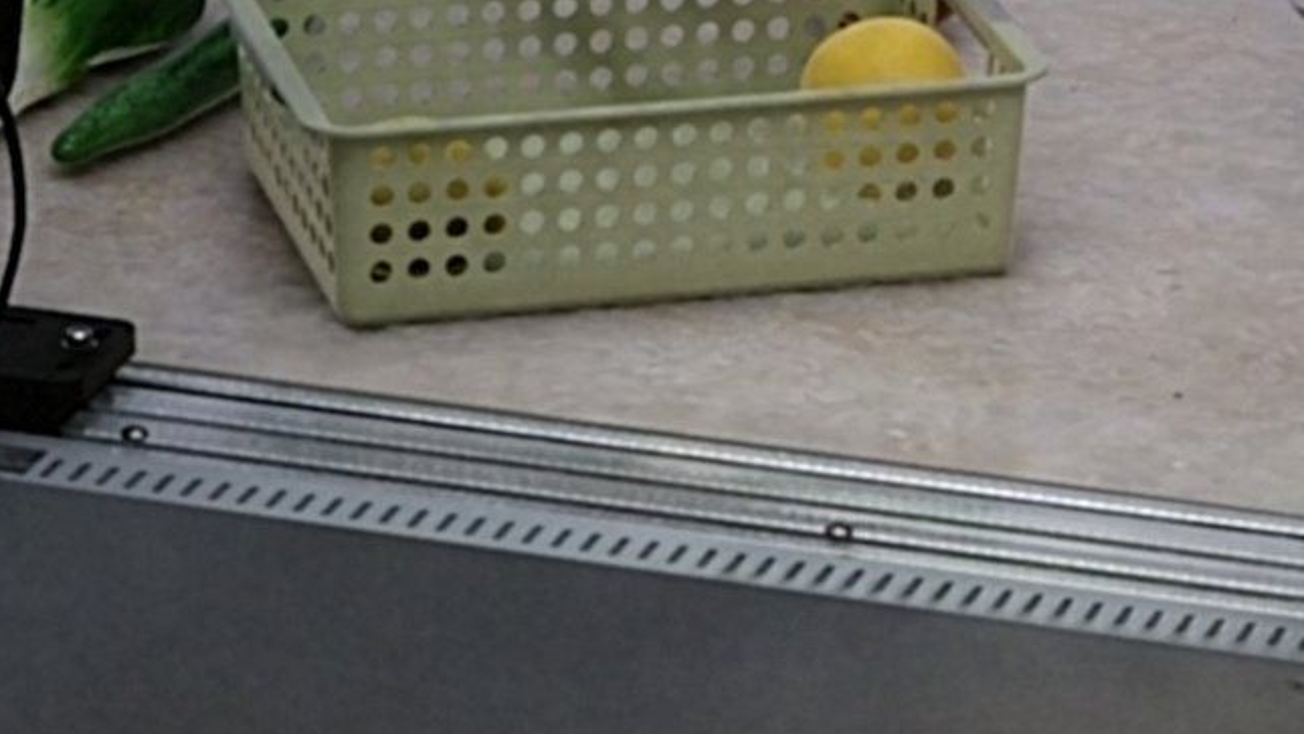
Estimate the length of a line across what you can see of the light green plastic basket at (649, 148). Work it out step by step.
Physical size ≈ 31.7 cm
Edge pixels: (244, 143), (1026, 87)
Size in the image = √((1026 − 244)² + (143 − 87)²) = 784 px
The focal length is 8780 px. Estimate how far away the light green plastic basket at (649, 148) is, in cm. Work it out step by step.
Distance = focal length × physical size ÷ size in the image = 8780 × 31.7 ÷ 784 = 355.0 cm
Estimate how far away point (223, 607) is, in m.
3.122
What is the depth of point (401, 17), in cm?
355.3
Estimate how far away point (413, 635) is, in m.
3.096
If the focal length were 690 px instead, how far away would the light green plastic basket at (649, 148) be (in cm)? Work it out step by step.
Distance = focal length × physical size ÷ size in the image = 690 × 31.7 ÷ 784 = 27.9 cm
